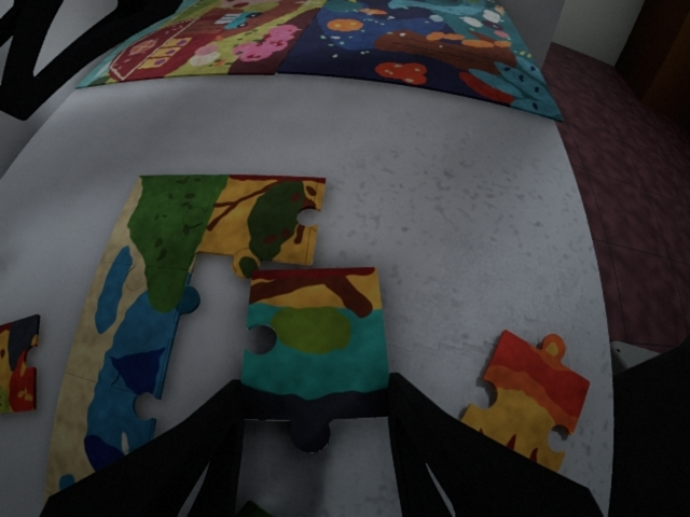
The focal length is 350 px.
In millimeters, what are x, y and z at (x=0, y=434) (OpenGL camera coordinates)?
(-182, -93, -103)

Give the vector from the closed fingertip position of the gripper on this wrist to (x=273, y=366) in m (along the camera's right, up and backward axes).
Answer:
(-0.015, 0.007, -0.005)

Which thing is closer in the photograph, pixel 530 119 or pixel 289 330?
pixel 289 330

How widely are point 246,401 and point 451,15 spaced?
422 mm

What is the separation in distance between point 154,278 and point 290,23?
0.288 meters

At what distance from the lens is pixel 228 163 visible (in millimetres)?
192

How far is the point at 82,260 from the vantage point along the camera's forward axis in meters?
0.157

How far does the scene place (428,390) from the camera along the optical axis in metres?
0.131

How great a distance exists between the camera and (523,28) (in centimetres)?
42.1

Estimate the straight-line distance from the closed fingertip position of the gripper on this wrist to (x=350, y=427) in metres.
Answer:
0.027

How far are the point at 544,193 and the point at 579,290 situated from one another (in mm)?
65

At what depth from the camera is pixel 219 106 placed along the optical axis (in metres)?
0.222

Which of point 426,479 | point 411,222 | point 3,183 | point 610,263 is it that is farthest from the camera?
point 610,263

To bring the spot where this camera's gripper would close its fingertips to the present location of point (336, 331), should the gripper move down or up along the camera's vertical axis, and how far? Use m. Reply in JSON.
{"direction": "up", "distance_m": 0.018}

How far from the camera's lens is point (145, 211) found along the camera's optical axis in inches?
6.71

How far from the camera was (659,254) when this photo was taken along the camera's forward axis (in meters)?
1.059

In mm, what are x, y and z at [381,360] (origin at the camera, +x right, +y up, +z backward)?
(12, -35, -117)

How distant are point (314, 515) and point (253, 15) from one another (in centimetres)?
42.5

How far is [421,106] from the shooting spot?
22.4 centimetres

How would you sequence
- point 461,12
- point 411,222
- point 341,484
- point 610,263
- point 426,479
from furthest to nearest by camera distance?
1. point 610,263
2. point 461,12
3. point 411,222
4. point 341,484
5. point 426,479

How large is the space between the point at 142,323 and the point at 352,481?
11.1 centimetres

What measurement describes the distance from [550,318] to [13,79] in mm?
235

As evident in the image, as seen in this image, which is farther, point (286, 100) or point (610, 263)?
point (610, 263)

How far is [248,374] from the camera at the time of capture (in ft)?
0.373

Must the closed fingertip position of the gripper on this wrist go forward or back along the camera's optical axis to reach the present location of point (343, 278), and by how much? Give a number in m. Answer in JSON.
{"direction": "forward", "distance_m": 0.025}

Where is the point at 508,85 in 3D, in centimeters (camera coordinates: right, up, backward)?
(13.5, 14.3, -24.4)

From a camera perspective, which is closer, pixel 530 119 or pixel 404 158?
pixel 404 158
